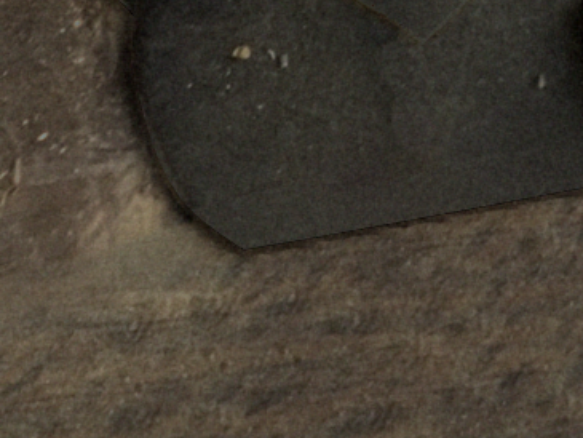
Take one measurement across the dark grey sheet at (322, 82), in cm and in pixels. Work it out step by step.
Real size ~ 15.2 cm
Opposite edges: (147, 129), (582, 13)
Size in the image = sqrt((582 - 147)**2 + (129 - 13)**2) = 450 px
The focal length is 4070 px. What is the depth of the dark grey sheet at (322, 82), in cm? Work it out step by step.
Distance = focal length * real size / size in the image = 4070 * 15.2 / 450 = 137.5 cm
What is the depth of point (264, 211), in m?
1.35
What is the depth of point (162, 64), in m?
1.39
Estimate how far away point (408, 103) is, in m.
1.36
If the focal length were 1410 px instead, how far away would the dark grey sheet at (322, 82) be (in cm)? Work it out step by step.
Distance = focal length * real size / size in the image = 1410 * 15.2 / 450 = 47.6 cm
